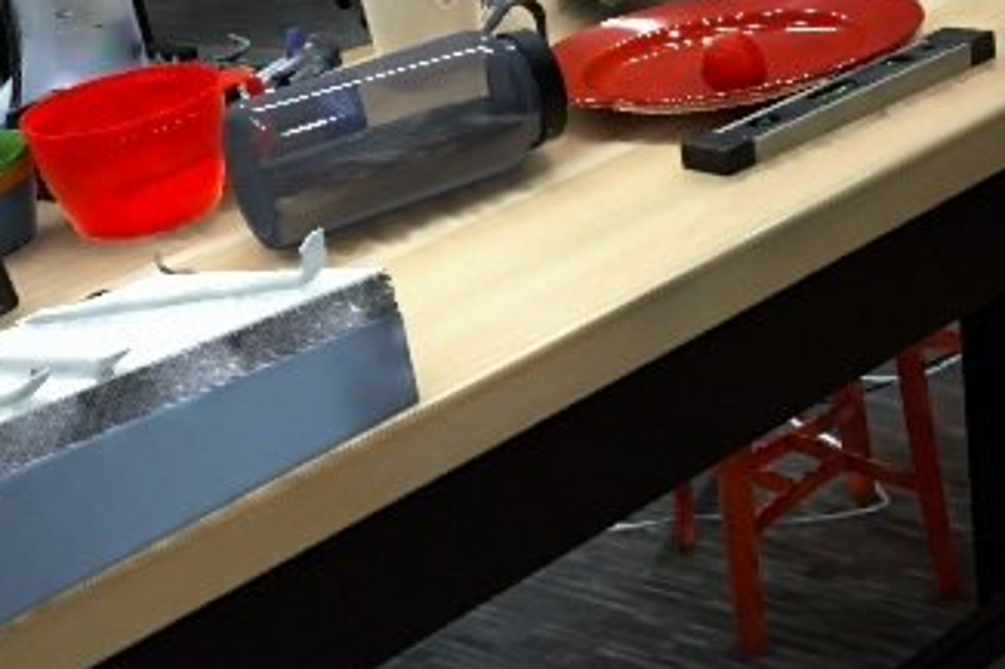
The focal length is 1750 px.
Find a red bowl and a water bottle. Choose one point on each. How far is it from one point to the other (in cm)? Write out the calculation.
Red bowl: pixel (103, 171), depth ~ 110.4 cm
Water bottle: pixel (482, 109), depth ~ 103.4 cm
Offset in the image plane ~ 23.3 cm
Depth offset = 110.4 - 103.4 = 7.0 cm
Total distance = sqrt(offset in the image plane**2 + depth offset**2) = sqrt(23.3**2 + 7.0**2) = 24.3 cm
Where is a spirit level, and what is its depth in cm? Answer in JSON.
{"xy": [821, 100], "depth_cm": 103.6}
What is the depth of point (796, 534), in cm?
246.9
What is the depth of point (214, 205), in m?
1.160
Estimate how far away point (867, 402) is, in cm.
276.7
